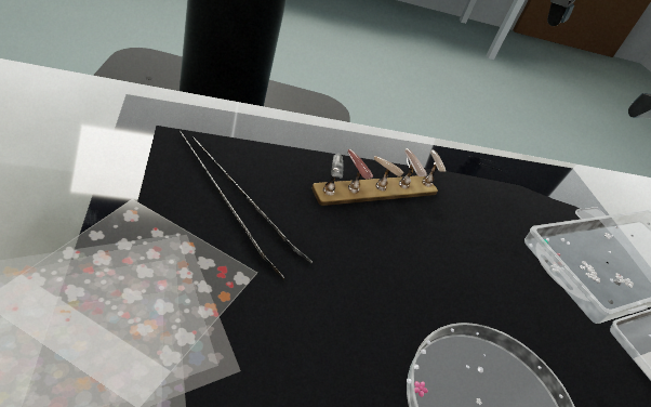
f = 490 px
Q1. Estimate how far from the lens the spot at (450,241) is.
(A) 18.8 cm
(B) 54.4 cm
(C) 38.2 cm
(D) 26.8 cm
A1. (C)

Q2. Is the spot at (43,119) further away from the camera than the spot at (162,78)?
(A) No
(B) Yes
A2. (A)

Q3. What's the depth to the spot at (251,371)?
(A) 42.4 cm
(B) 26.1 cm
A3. (B)

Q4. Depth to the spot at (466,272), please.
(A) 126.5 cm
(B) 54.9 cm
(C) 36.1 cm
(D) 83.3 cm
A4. (C)

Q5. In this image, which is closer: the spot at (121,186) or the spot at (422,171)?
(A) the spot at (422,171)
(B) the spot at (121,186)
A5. (B)

